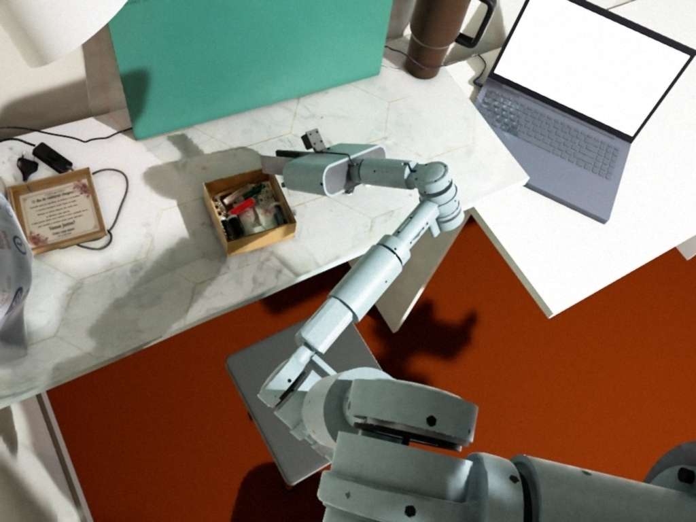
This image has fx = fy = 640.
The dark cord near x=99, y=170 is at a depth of 1.11 m.
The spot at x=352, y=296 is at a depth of 0.82 m.
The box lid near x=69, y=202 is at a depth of 1.08 m.
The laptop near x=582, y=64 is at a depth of 1.39 m.
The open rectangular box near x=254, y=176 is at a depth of 1.13 m.
